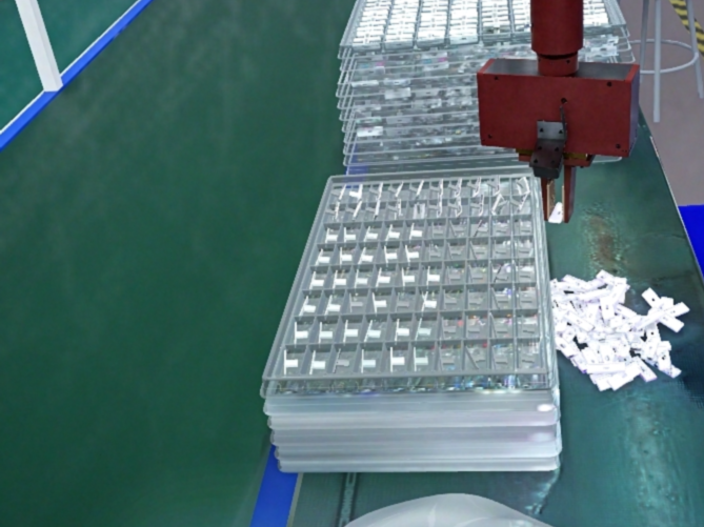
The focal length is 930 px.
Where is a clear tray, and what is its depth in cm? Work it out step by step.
Location: (364, 454)
Endpoints: (275, 457), (561, 445)
Size in the image = √((561 - 275)² + (457 - 445)²) = 286 px
Physical size ≈ 24.9 cm
Depth = focal length · physical size / size in the image = 930 · 24.9 / 286 = 81.0 cm
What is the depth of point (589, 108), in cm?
83.5
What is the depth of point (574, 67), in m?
0.836
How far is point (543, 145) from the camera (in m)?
0.860
